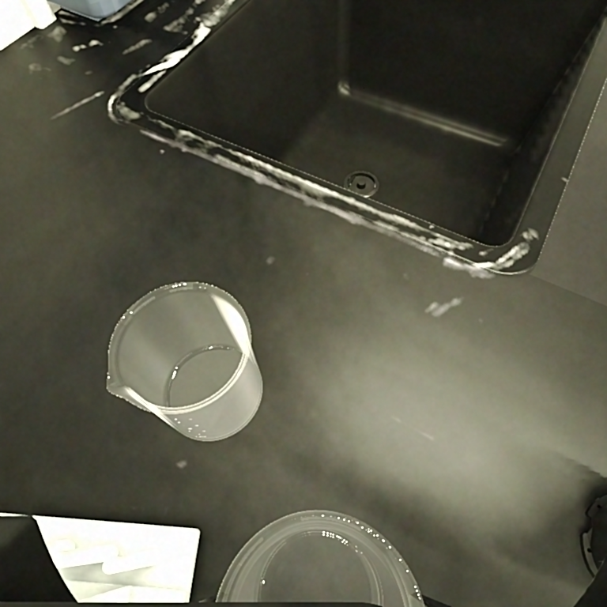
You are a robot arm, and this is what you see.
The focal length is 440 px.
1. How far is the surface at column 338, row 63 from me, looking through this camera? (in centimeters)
From the viewpoint of this photo, the surface at column 338, row 63 is 83.1 cm away.
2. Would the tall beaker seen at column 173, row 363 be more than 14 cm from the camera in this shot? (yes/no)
Yes.
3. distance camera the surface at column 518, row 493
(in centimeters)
From where the picture was taken, the surface at column 518, row 493 is about 27.9 cm away.
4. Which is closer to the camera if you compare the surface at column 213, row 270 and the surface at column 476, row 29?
Between the surface at column 213, row 270 and the surface at column 476, row 29, the one that comes first in depth is the surface at column 213, row 270.
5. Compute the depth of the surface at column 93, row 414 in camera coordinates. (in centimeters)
Relative to the camera, the surface at column 93, row 414 sits at a depth of 30.9 cm.
